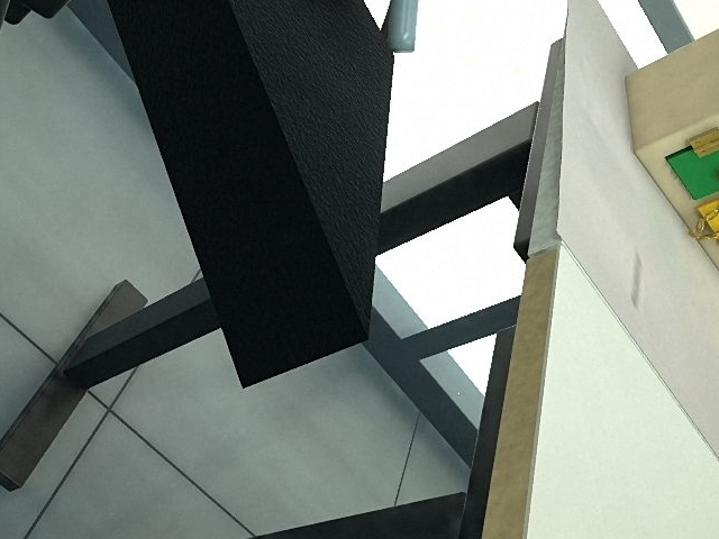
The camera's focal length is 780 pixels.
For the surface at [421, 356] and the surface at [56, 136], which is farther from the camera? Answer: surface at [421, 356]
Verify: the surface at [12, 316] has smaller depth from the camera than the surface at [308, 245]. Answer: No.
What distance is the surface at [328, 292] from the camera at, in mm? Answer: 389
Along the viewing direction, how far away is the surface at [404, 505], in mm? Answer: 415
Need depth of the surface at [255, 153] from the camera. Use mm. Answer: 422
